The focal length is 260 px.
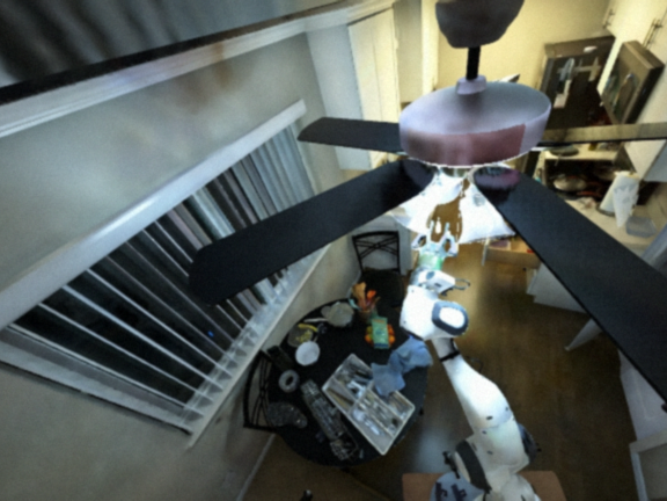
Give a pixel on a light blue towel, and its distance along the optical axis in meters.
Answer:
[388, 378], 1.537 meters

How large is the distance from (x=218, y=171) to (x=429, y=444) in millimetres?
2292

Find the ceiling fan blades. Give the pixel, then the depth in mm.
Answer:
(633, 306), 261 mm

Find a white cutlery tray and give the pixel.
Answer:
[379, 441]

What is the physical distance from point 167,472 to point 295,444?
2.144 feet

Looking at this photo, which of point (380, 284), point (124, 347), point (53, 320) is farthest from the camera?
point (380, 284)

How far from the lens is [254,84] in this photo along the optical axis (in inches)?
59.21

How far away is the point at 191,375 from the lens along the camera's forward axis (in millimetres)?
1646

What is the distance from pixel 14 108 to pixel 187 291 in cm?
94.6

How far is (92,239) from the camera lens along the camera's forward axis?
1.00m

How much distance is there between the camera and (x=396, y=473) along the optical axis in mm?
1825

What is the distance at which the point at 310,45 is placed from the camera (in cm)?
181.1

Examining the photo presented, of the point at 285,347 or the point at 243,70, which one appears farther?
the point at 285,347

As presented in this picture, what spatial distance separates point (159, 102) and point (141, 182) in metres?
0.33

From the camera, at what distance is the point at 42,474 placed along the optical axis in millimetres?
1047

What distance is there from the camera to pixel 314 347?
1.86m

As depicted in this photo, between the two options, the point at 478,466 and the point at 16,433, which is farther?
the point at 16,433

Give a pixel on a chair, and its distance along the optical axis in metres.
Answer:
[266,357], 1.890 metres

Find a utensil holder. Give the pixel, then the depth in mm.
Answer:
(367, 307), 1904 mm

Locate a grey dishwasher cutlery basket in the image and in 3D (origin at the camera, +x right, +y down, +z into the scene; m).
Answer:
(313, 405), at (-0.091, 0.880, 1.511)

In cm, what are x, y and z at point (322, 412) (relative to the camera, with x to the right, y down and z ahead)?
(-3.8, 91.3, 149.4)

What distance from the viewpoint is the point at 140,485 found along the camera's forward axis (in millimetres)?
1354

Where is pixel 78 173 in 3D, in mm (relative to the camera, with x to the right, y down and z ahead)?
(-846, -261, 987)
